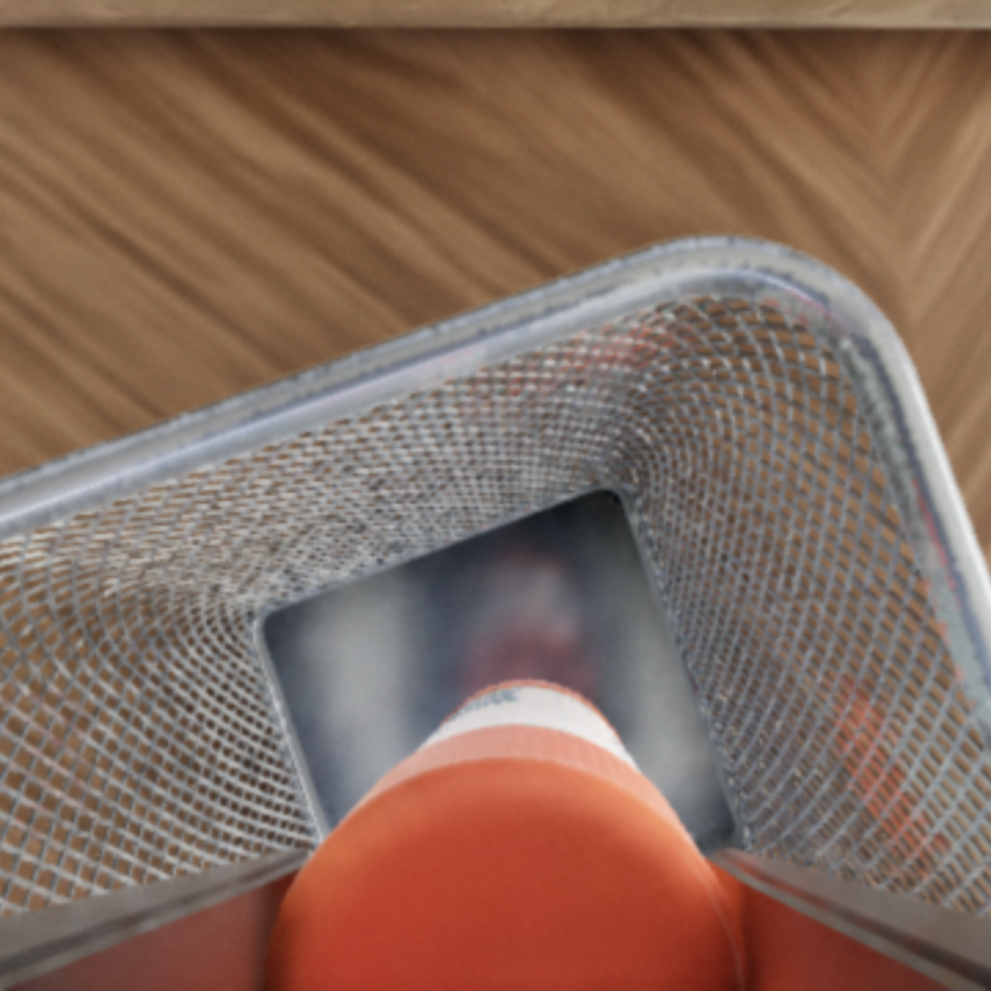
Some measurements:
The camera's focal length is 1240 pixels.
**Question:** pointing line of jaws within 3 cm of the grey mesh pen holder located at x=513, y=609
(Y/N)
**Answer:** N

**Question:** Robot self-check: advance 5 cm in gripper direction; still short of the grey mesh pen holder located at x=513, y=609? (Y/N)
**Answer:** Y

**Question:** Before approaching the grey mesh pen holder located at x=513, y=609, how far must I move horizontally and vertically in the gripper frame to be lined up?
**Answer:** left 0.2 cm, down 5.5 cm

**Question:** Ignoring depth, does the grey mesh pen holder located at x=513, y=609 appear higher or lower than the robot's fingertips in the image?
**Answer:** higher

